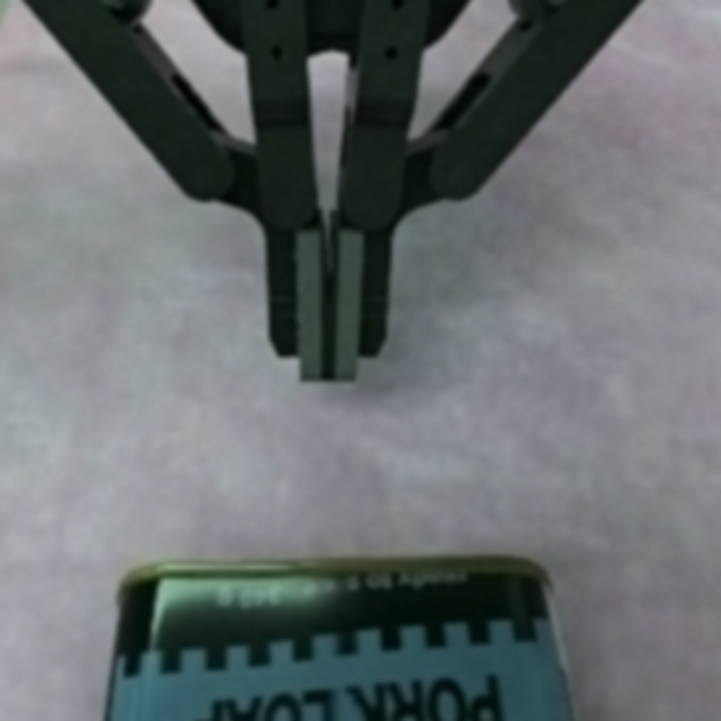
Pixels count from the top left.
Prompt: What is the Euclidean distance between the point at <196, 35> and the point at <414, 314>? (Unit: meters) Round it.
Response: 0.18 meters

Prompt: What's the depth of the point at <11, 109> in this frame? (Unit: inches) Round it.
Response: 13 inches

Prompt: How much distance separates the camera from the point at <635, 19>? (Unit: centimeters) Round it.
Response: 39 centimeters

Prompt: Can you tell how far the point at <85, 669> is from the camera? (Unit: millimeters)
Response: 196 millimeters

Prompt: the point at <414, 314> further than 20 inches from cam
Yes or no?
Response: no

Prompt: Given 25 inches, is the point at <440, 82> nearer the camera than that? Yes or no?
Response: yes

